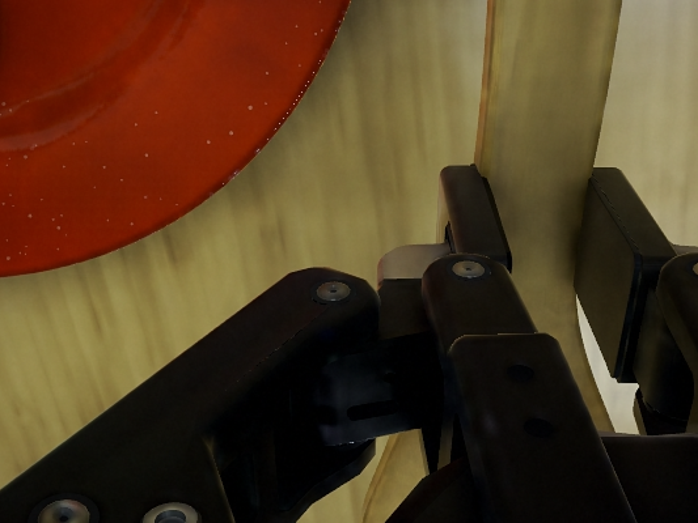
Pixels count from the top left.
**Question:** Can you measure the surface at (26, 16) to the surface at (642, 256)?
**Answer:** Approximately 200 millimeters.

**Question:** Between the surface at (630, 302) and the surface at (631, 207), what's the distance?
**Answer:** Best guess: 19 millimeters.

**Question:** Give me the range from the camera to the surface at (595, 239).
**Answer:** The camera is 156 millimeters from the surface at (595, 239).

**Question:** distance from the surface at (320, 90) to the surface at (689, 86)?
**Answer:** Roughly 109 millimeters.

**Question:** Work out how far the surface at (631, 207) is from the camera's viewpoint.
**Answer:** Looks like 150 millimeters.

**Question:** distance camera the surface at (26, 16)
**Answer:** I'd estimate 267 millimeters.

**Question:** What's the distance from my viewpoint to the surface at (630, 302)?
**Answer:** 139 millimeters from the camera.

**Question:** How far away from the viewer does the surface at (320, 90) sit?
**Answer:** About 281 millimeters from the camera.

